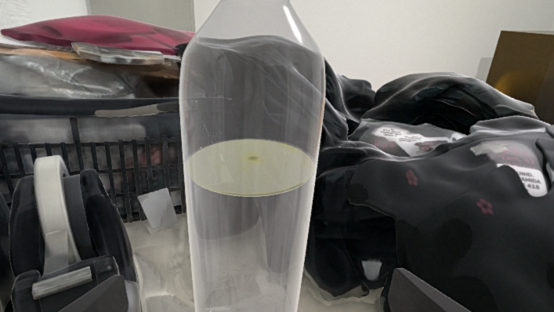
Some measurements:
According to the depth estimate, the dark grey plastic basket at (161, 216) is 36.3 cm from the camera.
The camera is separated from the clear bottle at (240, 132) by 16.4 cm.
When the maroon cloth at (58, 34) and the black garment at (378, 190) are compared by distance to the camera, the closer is the black garment.
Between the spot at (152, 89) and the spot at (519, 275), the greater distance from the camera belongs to the spot at (152, 89).
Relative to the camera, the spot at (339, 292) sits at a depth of 31.1 cm.
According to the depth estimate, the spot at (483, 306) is 24.1 cm from the camera.
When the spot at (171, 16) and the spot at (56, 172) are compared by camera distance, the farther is the spot at (171, 16).
